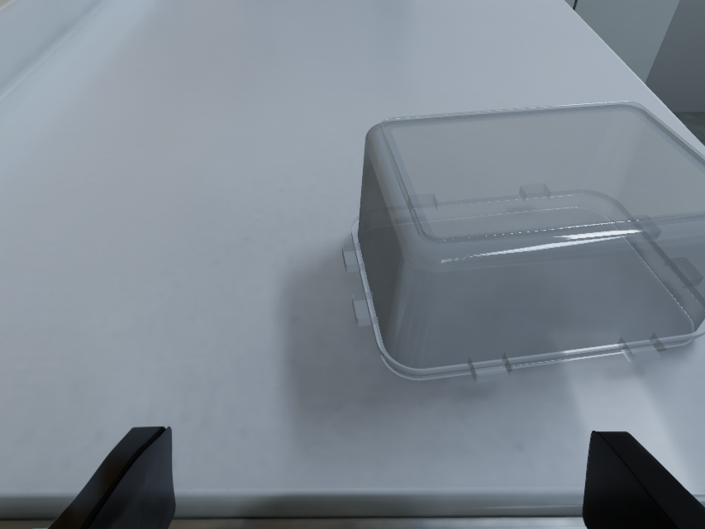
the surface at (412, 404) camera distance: 0.234 meters
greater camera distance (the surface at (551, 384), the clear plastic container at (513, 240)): The surface at (551, 384)
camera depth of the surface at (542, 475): 0.210 meters
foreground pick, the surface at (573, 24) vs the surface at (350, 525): The surface at (350, 525)
